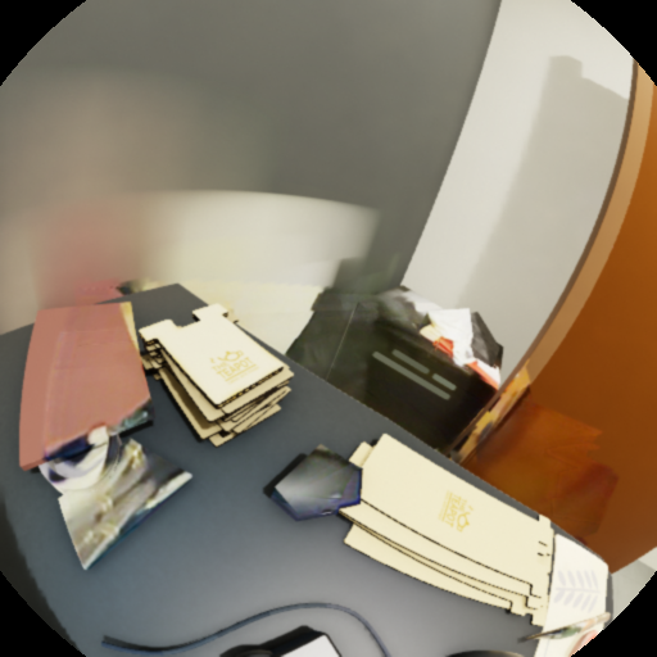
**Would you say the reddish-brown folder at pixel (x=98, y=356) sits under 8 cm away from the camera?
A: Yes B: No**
B: No

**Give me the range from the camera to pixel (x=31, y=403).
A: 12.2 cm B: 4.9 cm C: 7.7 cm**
A: 12.2 cm

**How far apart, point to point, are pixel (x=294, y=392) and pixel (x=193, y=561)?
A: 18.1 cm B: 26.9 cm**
A: 18.1 cm

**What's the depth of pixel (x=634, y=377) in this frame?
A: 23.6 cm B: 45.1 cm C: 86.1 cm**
B: 45.1 cm

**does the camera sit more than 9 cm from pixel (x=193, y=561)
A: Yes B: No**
A: Yes

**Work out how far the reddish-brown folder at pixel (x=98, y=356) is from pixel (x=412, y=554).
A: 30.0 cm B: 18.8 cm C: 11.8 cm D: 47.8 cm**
A: 30.0 cm

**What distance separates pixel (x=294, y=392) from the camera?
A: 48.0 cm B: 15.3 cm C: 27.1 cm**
C: 27.1 cm

